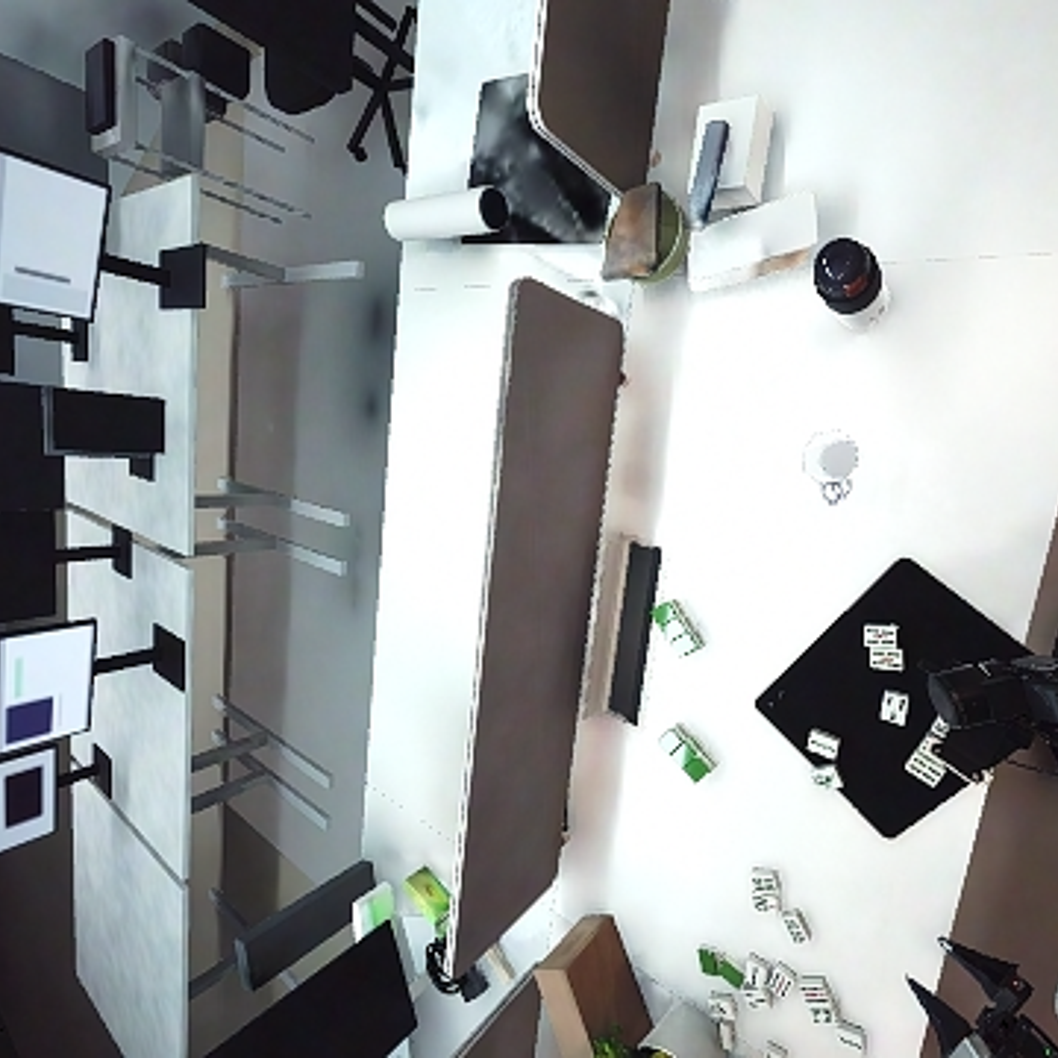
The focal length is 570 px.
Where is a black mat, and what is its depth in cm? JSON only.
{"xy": [839, 671], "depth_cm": 93.6}
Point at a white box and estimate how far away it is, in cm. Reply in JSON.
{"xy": [756, 121], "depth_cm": 89.0}
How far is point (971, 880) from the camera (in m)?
1.497
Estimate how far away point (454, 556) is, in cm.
142.4
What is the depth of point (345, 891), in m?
1.613
